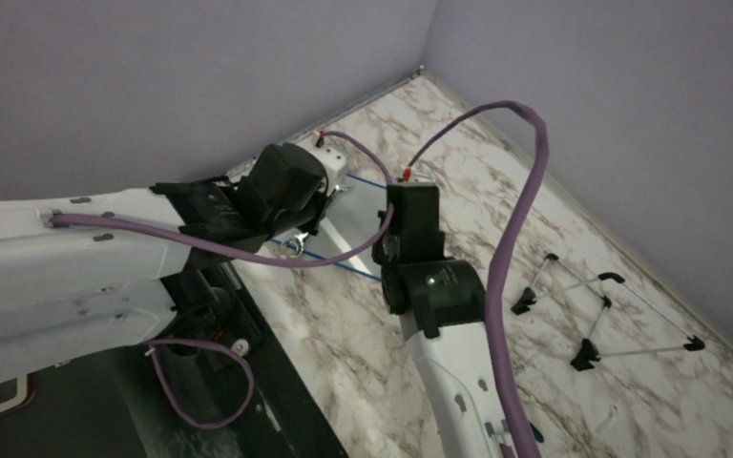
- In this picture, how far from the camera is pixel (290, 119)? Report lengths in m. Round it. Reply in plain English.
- I'd estimate 0.54 meters.
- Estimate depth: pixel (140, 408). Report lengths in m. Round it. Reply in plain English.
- About 0.35 meters from the camera.
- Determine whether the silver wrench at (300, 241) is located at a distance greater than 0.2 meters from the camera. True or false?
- True.
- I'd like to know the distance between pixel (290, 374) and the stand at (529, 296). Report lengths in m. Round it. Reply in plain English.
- Best guess: 0.48 meters.
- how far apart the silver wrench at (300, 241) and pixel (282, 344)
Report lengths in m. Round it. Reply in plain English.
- Around 0.19 meters.
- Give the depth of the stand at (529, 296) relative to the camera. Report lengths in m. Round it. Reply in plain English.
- The depth is 0.43 meters.
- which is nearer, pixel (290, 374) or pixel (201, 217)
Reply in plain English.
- Pixel (201, 217) is closer.
